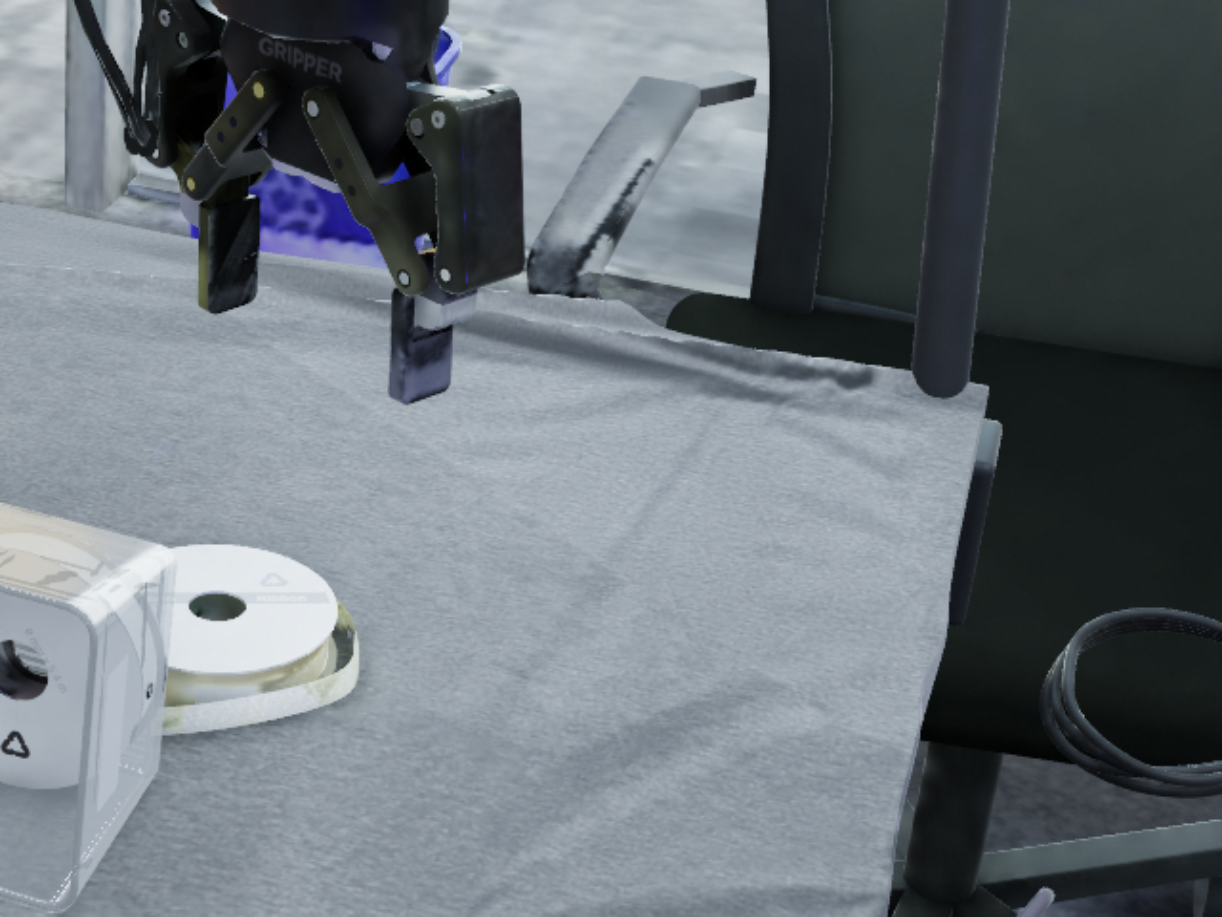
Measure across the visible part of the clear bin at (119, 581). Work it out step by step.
Physical span ≈ 10.8 cm
Edge pixels: (88, 525), (88, 878)
Span in the image = 878 - 525 = 353 px
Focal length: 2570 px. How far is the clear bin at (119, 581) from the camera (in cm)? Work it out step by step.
Depth = focal length * physical span / span in the image = 2570 * 10.8 / 353 = 78.6 cm
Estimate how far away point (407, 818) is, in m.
0.821
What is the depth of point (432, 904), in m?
0.784
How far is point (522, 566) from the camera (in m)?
0.967
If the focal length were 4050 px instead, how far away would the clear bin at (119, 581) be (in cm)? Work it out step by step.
Depth = focal length * physical span / span in the image = 4050 * 10.8 / 353 = 123.9 cm
